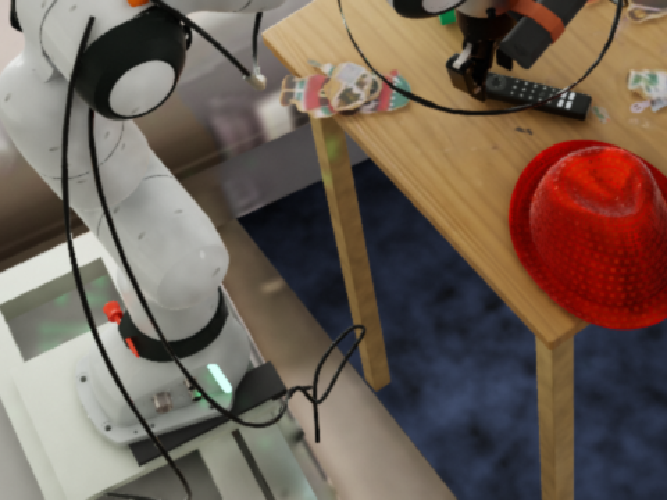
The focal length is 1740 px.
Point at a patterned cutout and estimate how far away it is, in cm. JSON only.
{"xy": [318, 107], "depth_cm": 219.5}
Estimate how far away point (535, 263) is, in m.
2.037
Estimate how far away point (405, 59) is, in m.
2.226
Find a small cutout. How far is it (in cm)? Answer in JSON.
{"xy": [350, 79], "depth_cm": 220.6}
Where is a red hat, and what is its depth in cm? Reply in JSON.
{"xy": [599, 240], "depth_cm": 194.7}
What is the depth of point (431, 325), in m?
3.099
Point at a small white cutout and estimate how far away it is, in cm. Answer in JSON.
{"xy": [656, 88], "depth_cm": 215.6}
